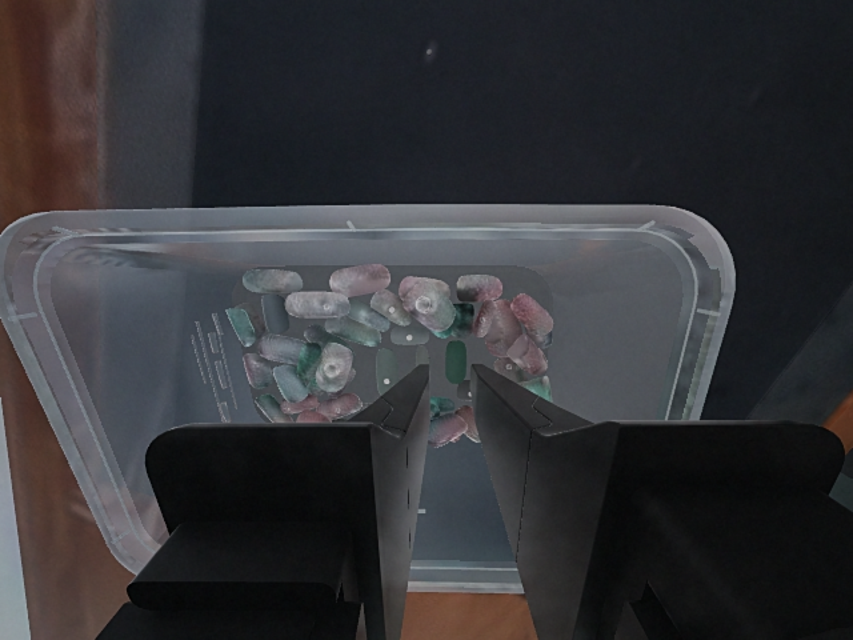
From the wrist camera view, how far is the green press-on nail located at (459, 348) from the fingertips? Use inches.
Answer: ~0.6 inches
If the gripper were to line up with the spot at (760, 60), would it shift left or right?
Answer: right
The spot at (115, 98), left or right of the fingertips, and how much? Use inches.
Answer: left: 4.9 inches
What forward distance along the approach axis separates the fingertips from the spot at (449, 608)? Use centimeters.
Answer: ~2.1 centimeters
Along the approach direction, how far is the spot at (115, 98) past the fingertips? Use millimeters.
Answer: ~26 millimeters
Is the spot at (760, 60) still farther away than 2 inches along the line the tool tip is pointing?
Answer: no
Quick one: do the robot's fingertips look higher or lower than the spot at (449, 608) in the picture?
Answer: higher
